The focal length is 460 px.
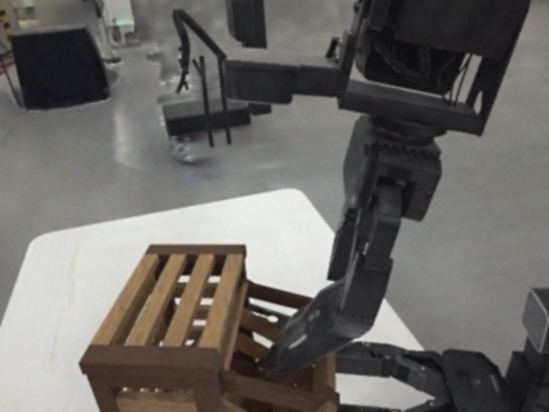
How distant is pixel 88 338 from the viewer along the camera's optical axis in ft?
2.29

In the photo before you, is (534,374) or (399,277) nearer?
(534,374)

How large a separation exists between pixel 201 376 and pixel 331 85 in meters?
0.23

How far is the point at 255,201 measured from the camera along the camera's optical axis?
1058 mm

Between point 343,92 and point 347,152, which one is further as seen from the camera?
point 347,152

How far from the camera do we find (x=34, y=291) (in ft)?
2.66

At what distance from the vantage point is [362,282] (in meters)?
0.32

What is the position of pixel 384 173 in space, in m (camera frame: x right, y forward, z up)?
(0.072, 0.299, 0.021)

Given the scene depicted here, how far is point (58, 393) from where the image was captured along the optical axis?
2.007 feet

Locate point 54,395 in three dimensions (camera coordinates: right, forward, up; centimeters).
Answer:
(-29.3, 60.9, -25.2)

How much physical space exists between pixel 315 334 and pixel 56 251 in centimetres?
71.9

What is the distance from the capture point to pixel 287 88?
29.5cm

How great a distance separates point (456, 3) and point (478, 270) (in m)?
1.93

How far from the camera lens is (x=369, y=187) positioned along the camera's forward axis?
0.30 meters

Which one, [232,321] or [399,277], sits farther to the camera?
[399,277]

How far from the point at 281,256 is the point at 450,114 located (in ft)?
1.93

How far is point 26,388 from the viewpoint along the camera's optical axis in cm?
62.2
